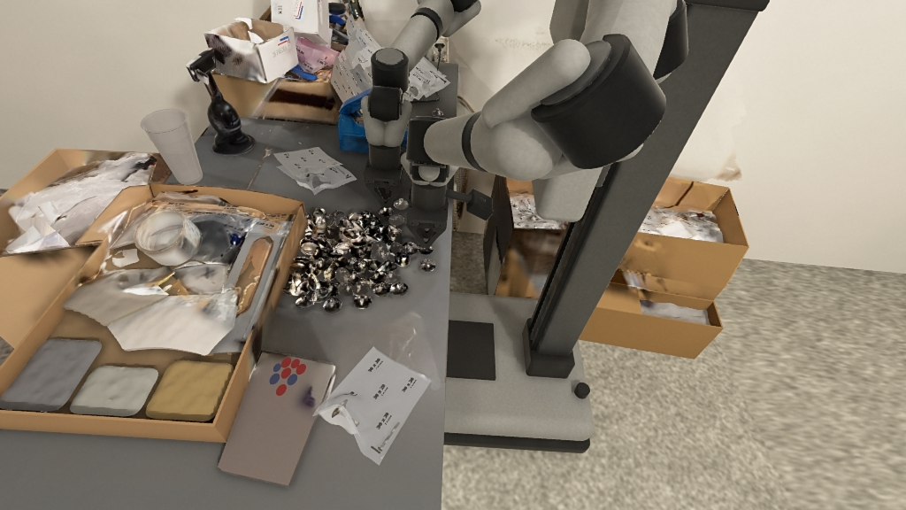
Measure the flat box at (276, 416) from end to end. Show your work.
Physical size ≈ 16.7 cm
Edge pixels: (253, 479), (299, 357)
Apparent size = sqrt((299 - 253)^2 + (479 - 357)^2) = 130 px
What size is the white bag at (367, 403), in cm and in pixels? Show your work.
Physical size ≈ 12.1 cm
Edge pixels: (349, 433), (394, 361)
Apparent size = sqrt((394 - 349)^2 + (433 - 361)^2) = 85 px
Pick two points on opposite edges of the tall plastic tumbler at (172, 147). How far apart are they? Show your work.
Physical size ≈ 6.6 cm
Edge pixels: (162, 155), (191, 135)
Apparent size = sqrt((191 - 162)^2 + (155 - 135)^2) = 35 px
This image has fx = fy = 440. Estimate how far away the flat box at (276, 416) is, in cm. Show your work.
Depth = focal length * physical size / apparent size = 440 * 16.7 / 130 = 56.5 cm
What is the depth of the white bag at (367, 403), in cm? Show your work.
Depth = focal length * physical size / apparent size = 440 * 12.1 / 85 = 62.6 cm
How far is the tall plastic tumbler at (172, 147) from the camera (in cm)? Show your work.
Depth = focal length * physical size / apparent size = 440 * 6.6 / 35 = 83.0 cm
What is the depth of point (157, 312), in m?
0.646
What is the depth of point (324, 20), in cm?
112.5
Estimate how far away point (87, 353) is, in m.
0.598
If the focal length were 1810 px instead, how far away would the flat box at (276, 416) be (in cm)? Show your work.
Depth = focal length * physical size / apparent size = 1810 * 16.7 / 130 = 232.5 cm
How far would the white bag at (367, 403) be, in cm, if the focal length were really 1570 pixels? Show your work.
Depth = focal length * physical size / apparent size = 1570 * 12.1 / 85 = 223.5 cm
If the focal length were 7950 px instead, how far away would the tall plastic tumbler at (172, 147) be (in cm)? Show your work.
Depth = focal length * physical size / apparent size = 7950 * 6.6 / 35 = 1499.1 cm
